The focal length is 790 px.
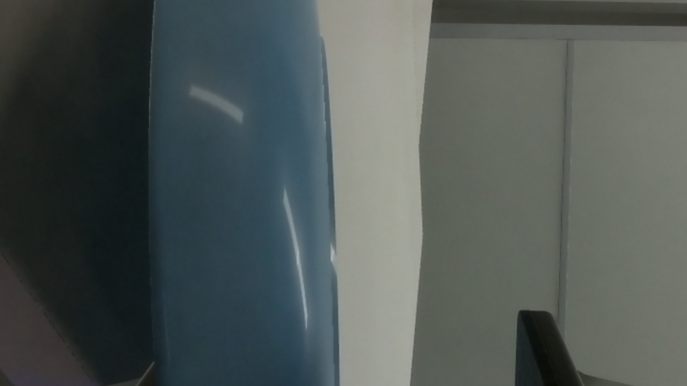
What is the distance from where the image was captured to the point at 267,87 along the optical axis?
5.30 inches

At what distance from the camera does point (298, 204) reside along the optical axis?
5.30 inches

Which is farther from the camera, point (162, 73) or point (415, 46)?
point (415, 46)

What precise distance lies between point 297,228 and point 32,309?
0.075 metres

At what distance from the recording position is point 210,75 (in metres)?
0.129

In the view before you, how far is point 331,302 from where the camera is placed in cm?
14.9

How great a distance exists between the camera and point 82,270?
19.0 centimetres

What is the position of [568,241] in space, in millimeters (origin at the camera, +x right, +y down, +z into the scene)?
(510, 109, 1752)

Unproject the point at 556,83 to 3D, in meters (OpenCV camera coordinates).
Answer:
(0.486, -0.249, 1.772)

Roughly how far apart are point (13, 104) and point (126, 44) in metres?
0.054

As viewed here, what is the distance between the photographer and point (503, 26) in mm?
1793

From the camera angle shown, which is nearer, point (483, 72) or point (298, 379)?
point (298, 379)

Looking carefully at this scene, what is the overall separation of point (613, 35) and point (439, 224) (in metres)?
0.581

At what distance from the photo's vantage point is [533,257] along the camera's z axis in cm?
176.6

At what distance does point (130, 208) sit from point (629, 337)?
66.75 inches

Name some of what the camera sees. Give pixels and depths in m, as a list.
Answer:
- blue plate (225, 38): 0.133 m

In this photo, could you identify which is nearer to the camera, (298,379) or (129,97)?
(298,379)

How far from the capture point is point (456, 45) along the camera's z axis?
5.948 ft
